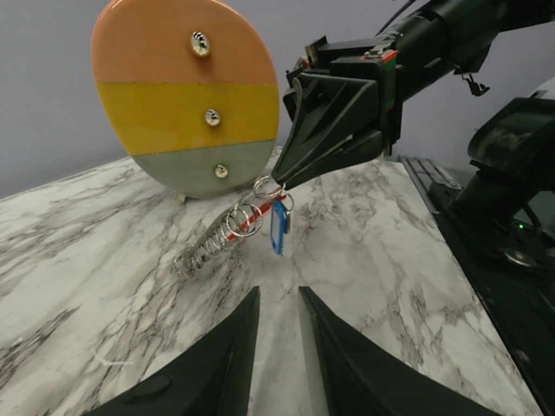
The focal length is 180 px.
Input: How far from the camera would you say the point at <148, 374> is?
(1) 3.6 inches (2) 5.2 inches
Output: 2
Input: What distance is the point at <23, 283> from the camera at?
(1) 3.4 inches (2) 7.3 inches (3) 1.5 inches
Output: 2
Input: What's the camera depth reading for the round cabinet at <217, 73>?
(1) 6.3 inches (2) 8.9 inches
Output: 2
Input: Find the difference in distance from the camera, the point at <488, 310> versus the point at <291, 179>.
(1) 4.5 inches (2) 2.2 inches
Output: 2
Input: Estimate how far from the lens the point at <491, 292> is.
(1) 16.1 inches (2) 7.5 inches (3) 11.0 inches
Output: 2
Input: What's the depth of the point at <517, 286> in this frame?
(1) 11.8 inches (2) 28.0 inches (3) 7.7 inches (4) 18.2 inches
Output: 3
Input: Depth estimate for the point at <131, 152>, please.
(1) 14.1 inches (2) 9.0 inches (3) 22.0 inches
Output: 2
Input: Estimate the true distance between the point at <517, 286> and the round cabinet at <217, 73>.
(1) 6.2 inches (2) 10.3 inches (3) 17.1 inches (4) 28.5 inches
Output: 3
